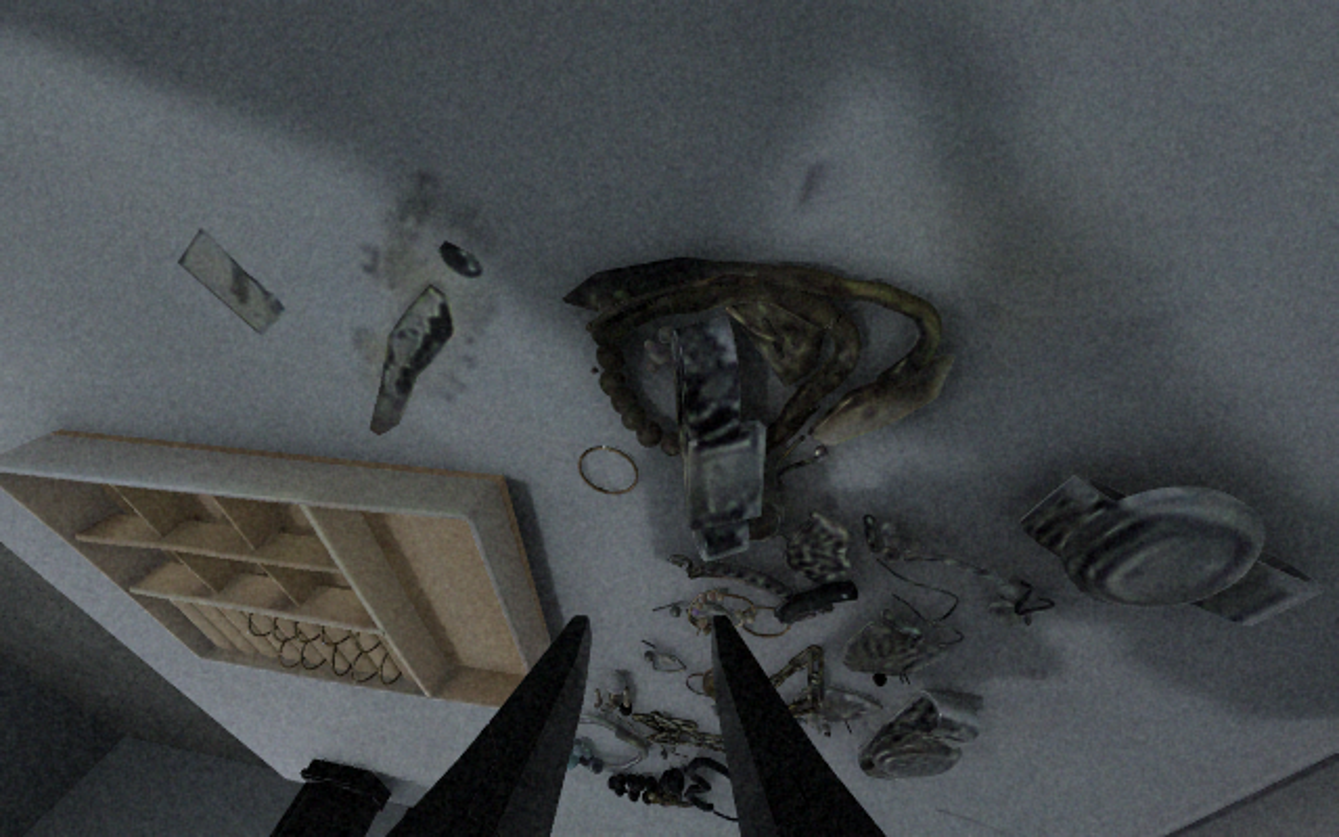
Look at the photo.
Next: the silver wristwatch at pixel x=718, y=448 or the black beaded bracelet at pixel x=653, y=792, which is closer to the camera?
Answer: the silver wristwatch
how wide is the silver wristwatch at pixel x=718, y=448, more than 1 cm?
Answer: yep
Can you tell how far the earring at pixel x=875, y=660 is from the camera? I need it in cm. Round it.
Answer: approx. 20 cm
